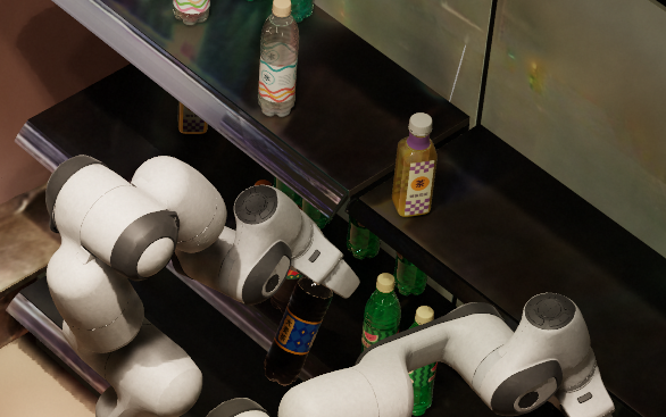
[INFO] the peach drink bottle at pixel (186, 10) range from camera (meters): 4.64
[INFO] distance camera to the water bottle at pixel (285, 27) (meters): 4.39
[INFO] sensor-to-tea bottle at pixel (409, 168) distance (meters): 4.29
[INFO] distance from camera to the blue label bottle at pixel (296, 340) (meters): 4.43
